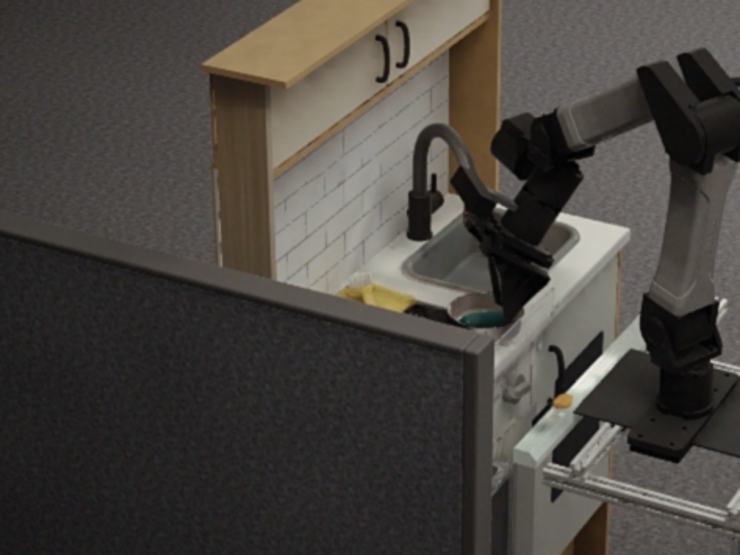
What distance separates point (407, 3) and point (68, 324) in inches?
22.46

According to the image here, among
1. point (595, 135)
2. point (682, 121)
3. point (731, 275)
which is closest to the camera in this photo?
point (682, 121)

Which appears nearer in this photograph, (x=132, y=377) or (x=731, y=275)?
(x=132, y=377)

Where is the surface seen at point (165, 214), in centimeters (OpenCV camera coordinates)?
(-41.8, -12.8, 470.7)

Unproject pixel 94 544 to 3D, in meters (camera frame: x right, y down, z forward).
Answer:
(-0.343, 0.333, 2.871)

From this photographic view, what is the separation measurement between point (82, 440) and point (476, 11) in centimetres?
81.1

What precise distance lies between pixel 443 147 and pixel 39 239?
30.54 inches

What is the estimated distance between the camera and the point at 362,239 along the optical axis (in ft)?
10.203

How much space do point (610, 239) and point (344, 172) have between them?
1.356 ft

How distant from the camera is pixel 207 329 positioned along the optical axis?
103.31 inches

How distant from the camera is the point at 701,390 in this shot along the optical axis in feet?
8.916

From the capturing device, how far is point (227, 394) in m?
2.652

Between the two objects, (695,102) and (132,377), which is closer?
(695,102)

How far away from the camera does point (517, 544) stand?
10.198 ft

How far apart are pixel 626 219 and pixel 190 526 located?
207.5 cm

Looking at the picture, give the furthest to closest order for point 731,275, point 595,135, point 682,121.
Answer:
point 731,275 → point 595,135 → point 682,121

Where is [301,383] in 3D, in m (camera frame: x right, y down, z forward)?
(-0.077, 0.120, 2.590)

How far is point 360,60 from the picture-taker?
2.850 m

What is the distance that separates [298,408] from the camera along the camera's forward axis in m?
2.608

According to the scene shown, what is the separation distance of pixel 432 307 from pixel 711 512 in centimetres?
54.6

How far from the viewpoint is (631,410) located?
9.118ft

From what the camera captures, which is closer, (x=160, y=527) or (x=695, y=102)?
(x=695, y=102)

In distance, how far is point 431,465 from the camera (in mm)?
2547
